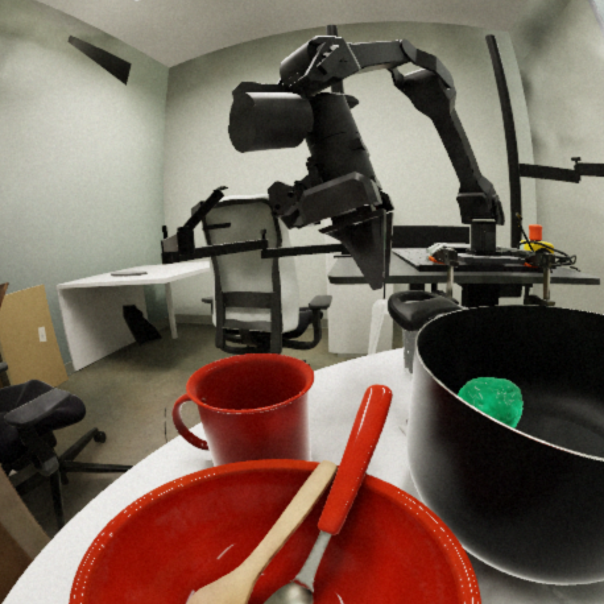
Query: Tell me the distance from the viewpoint to the small wooden spoon at (219, 602). (in inches) Roughly is fine.
Result: about 3 inches
Query: Please report the distance between the lens and the red mug at (243, 401). (in inches) Roughly is fine.
Result: about 10 inches
Query: Compared with the desk chair at (7, 430), is the point at (267, 124) farther from the camera? (yes/no)
Result: no
Query: In terms of distance from the camera, does the point at (193, 405) exceed the point at (259, 274)? (yes/no)
Result: yes
Query: If I'm looking through this camera, how far away is the point at (219, 259) in inches? Roughly is fine.
Result: about 56 inches
Query: Is the separation between the point at (541, 435) and the camera under 3 inches? (yes/no)
Result: no
Query: depth of the point at (232, 414)
(in inches) Roughly is fine.
Result: about 7 inches
Query: From the small wooden spoon at (219, 602), how far is the point at (541, 435) in inches? Roughly is fine.
Result: about 11 inches
